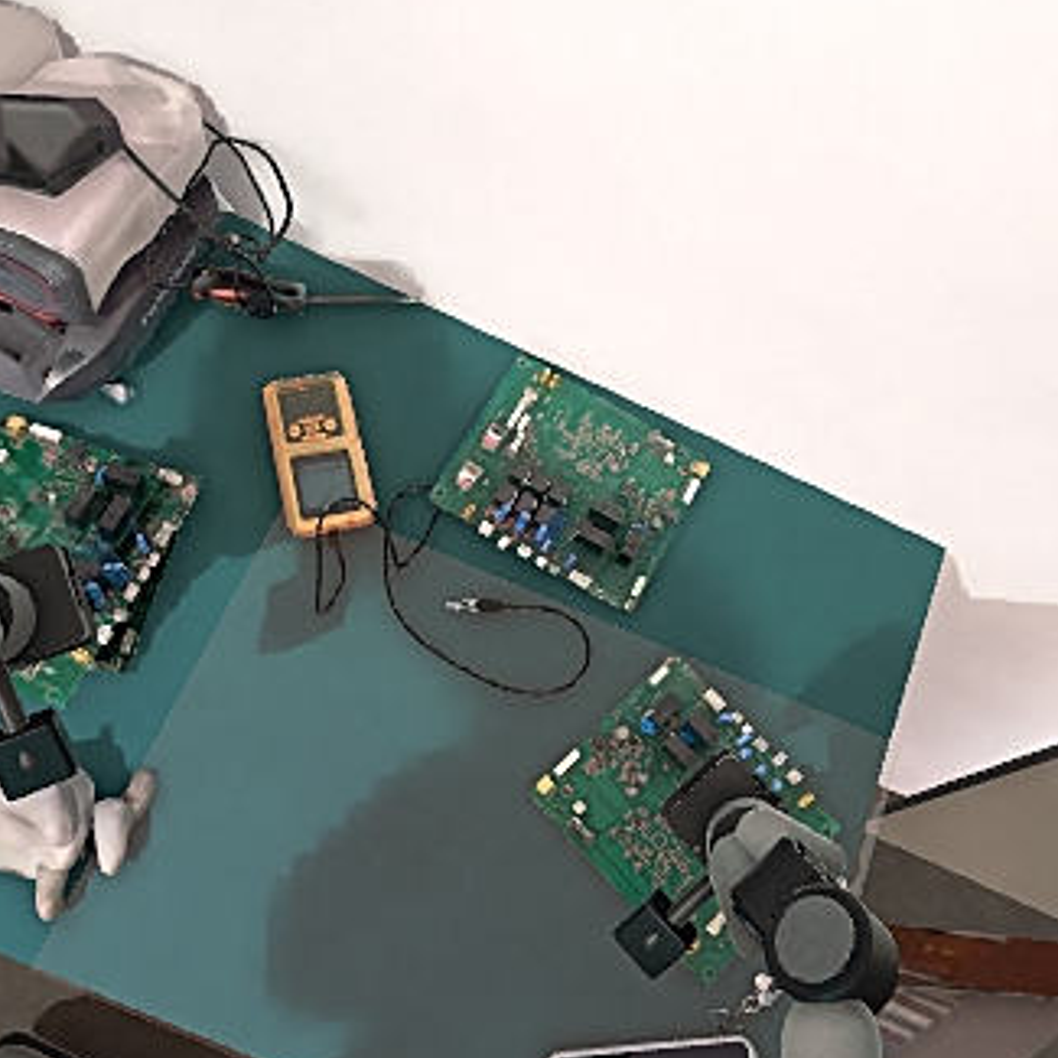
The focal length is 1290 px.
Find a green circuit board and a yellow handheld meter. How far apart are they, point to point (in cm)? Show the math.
Green circuit board: at (587, 515), depth: about 113.6 cm
Yellow handheld meter: at (336, 473), depth: about 106.9 cm
Offset in the image plane: about 20.7 cm
Depth offset = 113.6 - 106.9 = 6.7 cm
Distance = sqrt(offset in the image plane^2 + depth offset^2) = sqrt(20.7^2 + 6.7^2) = 21.8 cm
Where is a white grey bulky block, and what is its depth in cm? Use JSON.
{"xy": [115, 200], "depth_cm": 98.1}
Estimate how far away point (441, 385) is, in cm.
116.5
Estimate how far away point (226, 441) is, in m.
1.089
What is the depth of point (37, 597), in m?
0.803
